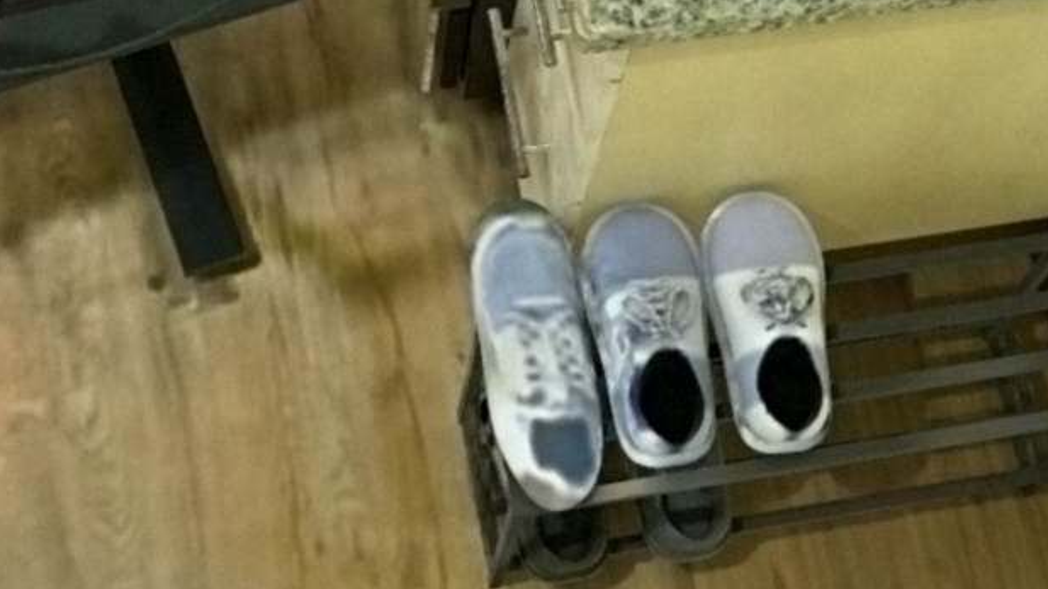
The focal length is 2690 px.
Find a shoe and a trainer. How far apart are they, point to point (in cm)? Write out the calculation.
Shoe: at (525, 301), depth: about 258.7 cm
Trainer: at (649, 374), depth: about 256.8 cm
Gap in the image plane: about 13.7 cm
Depth gap = 258.7 - 256.8 = 1.9 cm
Total distance = sqrt(gap in the image plane^2 + depth gap^2) = sqrt(13.7^2 + 1.9^2) = 13.8 cm
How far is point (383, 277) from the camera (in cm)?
296.7
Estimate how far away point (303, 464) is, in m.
2.867
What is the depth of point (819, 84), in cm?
245.2
